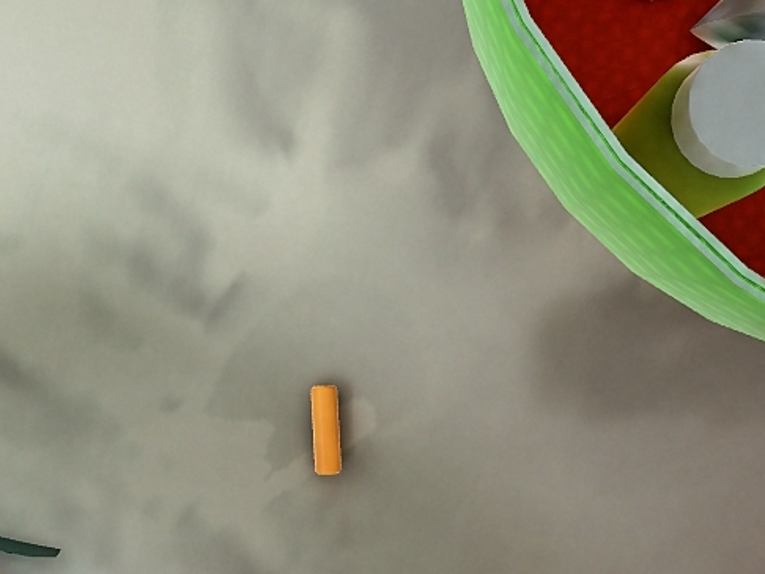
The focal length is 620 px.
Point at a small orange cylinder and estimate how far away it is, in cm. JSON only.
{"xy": [328, 459], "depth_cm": 30.0}
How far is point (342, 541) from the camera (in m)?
0.314
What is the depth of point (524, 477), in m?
0.313
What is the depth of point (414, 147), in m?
0.310
